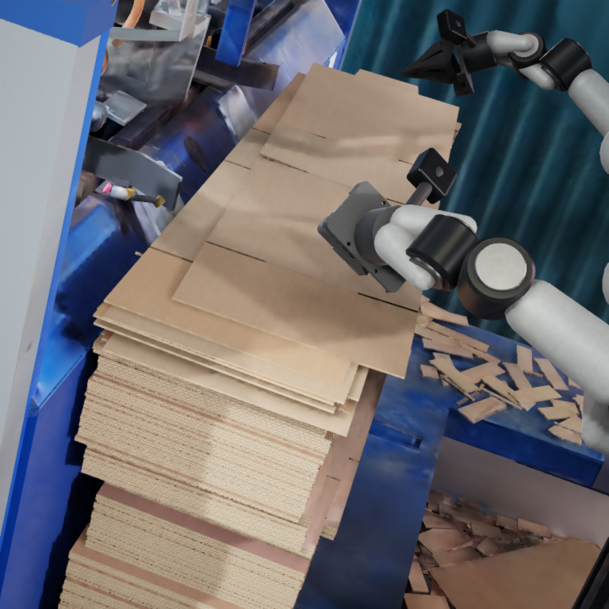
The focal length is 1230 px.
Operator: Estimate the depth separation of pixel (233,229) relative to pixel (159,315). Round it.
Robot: 0.2 metres.
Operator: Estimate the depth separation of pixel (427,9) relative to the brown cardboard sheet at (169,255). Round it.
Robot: 1.7 metres.
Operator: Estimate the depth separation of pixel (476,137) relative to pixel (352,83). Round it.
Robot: 1.1 metres.
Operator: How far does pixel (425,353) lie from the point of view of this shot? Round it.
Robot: 2.8 metres.
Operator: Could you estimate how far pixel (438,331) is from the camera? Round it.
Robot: 2.9 metres.
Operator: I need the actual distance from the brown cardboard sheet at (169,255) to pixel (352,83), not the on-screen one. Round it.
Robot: 0.8 metres.
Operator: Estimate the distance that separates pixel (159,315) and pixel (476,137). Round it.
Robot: 2.1 metres.
